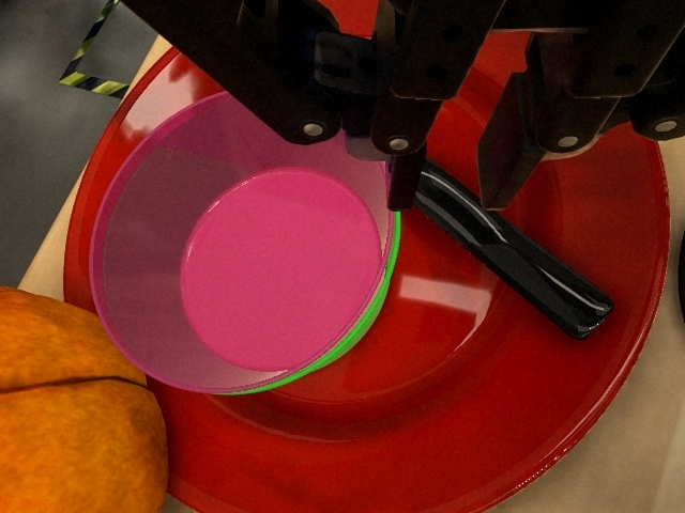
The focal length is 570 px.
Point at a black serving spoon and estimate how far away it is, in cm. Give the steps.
Position in the image: (575, 292)
Endpoints: (491, 270), (521, 231)
Size in the image = √((521 - 491)² + (270 - 231)²) = 49 px
Actual size ≈ 1.8 cm
Depth = focal length · actual size / size in the image = 570 · 1.8 / 49 = 20.9 cm
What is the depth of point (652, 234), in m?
0.20
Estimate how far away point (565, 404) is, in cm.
19.3
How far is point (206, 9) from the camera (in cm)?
8.4
